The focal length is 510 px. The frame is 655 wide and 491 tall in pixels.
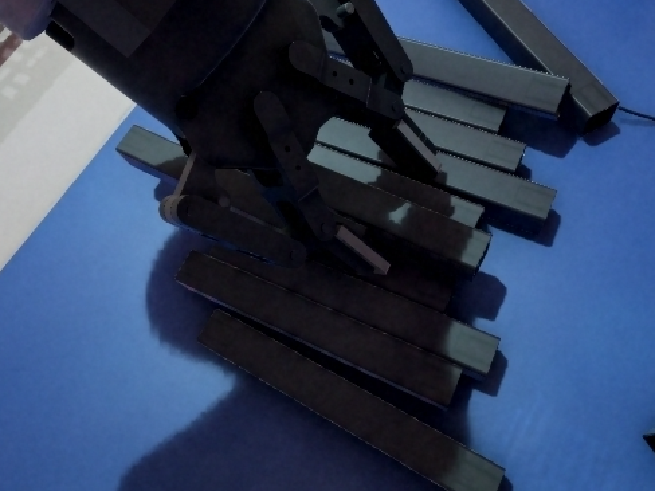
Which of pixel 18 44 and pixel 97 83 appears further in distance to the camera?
pixel 18 44

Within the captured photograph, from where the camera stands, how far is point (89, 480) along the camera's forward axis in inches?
11.16

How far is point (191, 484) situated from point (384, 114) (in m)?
0.217

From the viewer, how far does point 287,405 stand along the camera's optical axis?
0.915ft

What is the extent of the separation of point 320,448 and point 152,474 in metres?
0.094

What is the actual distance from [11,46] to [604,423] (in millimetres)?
527

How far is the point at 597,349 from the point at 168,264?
0.255m

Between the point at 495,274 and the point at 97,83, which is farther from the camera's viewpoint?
the point at 97,83

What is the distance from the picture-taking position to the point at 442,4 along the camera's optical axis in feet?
1.207

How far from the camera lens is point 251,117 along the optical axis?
0.197 metres

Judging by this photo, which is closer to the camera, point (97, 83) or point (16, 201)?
point (16, 201)

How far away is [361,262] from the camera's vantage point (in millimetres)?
241

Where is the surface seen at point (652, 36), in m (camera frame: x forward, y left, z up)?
(0.325, -0.212, 0.136)

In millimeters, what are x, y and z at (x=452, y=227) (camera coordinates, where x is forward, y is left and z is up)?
(255, -64, 9)

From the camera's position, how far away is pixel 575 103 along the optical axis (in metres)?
0.295

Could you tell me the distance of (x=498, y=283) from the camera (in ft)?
0.929

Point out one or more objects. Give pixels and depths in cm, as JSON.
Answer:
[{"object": "dark square tube", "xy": [385, 223], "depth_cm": 26.3}, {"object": "black square bar", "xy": [251, 299], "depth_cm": 28.4}]

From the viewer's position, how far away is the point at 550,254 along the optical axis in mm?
284
